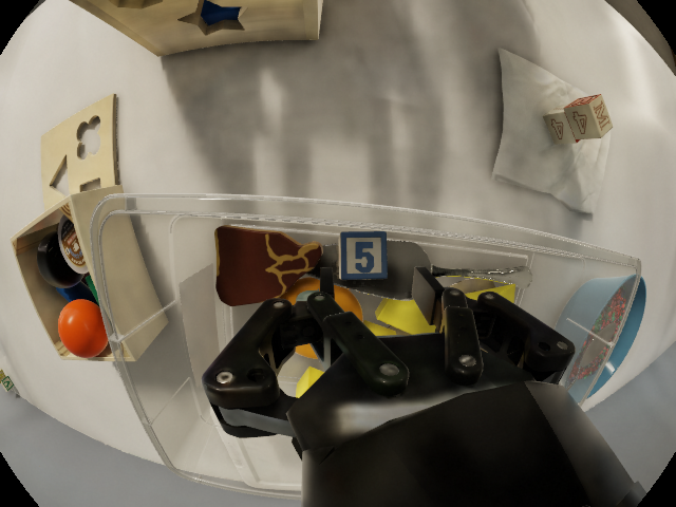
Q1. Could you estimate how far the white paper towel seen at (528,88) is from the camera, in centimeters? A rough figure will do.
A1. Maybe 17 cm.

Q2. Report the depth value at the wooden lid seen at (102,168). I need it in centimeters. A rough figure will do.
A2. About 17 cm.

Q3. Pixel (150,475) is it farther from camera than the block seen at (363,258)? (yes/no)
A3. Yes

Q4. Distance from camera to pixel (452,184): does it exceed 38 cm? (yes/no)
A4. No

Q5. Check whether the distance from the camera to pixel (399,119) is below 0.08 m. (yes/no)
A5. No

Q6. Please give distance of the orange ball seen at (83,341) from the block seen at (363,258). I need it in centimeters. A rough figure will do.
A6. About 23 cm apart.

